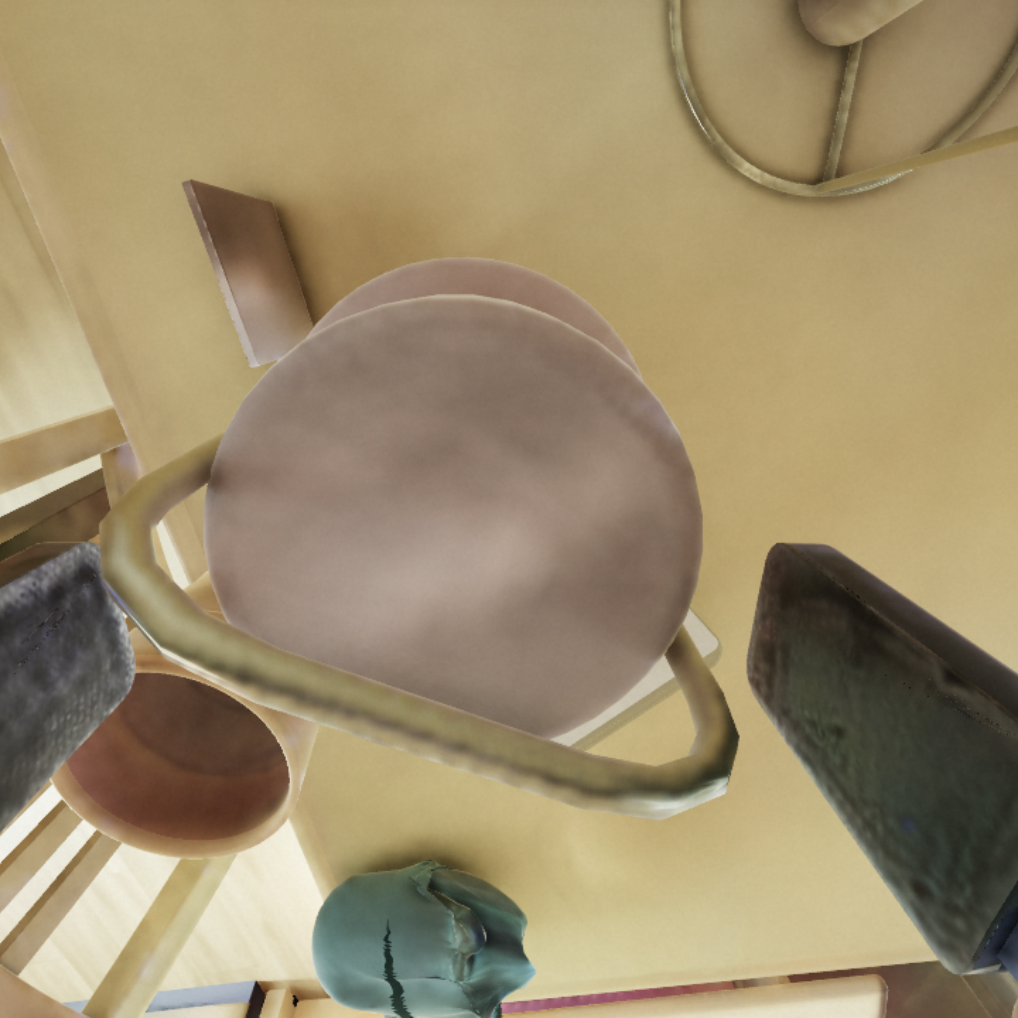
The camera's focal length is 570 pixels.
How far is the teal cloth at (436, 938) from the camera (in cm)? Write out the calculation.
Real size ≈ 14.6 cm
Endpoints: (312, 938), (523, 938)
Apparent size = 523 - 312 = 211 px
Depth = focal length * real size / apparent size = 570 * 14.6 / 211 = 39.4 cm
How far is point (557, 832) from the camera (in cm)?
42.6
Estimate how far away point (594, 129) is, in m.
0.260
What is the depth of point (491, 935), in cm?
37.5
